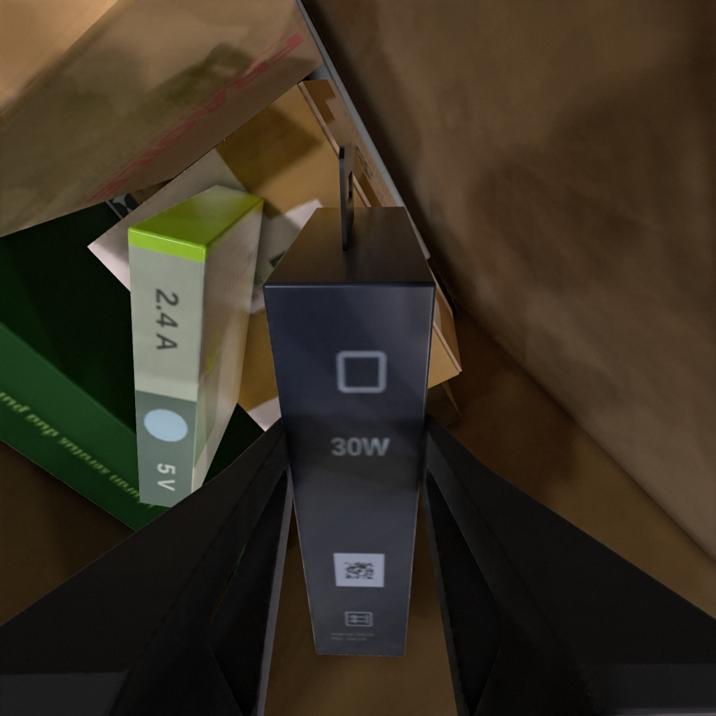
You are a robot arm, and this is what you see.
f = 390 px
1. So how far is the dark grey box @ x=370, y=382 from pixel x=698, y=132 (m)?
0.072 metres
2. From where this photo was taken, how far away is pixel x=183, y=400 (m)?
0.128 metres
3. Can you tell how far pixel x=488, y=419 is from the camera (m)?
0.258 metres
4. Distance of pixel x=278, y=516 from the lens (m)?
0.097 metres
